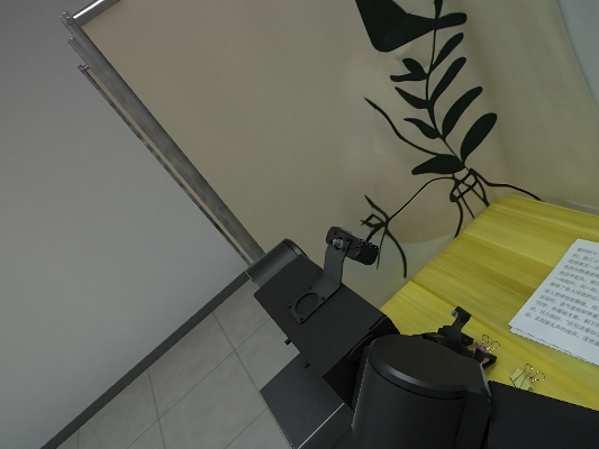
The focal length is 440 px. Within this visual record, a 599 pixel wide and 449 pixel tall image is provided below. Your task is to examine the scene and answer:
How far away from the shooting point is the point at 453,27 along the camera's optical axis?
1053mm

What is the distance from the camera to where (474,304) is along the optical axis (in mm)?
1120

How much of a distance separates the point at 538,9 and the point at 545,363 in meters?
0.707

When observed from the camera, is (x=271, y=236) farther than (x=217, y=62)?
Yes

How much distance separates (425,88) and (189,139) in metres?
0.632

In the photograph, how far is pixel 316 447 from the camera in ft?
2.053

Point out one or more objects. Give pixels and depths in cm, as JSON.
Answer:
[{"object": "booth curtain", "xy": [554, 145], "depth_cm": 107.0}, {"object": "white document", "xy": [588, 330], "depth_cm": 90.4}, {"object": "yellow binder clip", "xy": [522, 381], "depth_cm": 89.5}]

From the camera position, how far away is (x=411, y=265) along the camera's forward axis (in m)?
1.309

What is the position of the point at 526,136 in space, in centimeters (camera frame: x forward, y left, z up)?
(112.3, -58.6, 22.7)

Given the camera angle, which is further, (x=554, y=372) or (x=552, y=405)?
(x=554, y=372)

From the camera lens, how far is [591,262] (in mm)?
1016

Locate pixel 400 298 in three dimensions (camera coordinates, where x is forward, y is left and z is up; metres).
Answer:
(1.285, -0.296, -0.215)

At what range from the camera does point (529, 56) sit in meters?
0.933

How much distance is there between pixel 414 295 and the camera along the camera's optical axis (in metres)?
1.261

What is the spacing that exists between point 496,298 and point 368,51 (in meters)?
0.696

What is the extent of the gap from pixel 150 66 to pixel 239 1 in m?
0.232

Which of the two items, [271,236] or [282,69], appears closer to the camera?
[282,69]

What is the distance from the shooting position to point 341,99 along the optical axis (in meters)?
1.072
